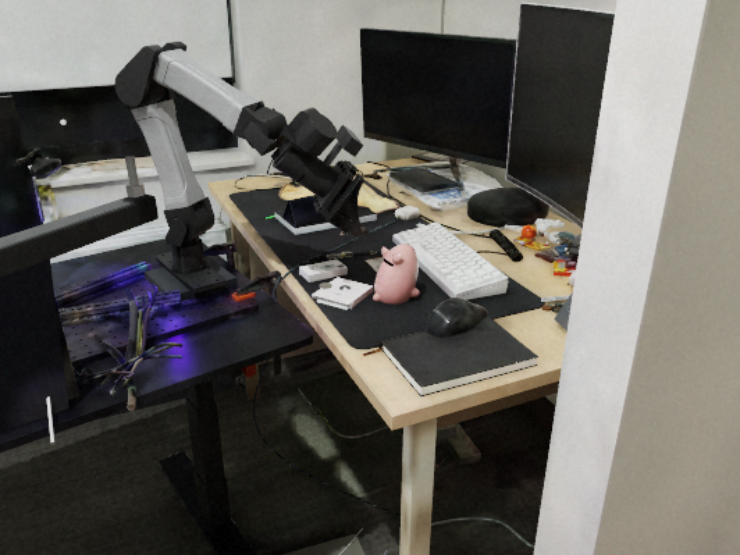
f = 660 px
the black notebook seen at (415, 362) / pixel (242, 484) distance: 1.04 m.
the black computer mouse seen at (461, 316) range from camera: 1.12 m.
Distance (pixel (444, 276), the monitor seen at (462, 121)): 0.59 m.
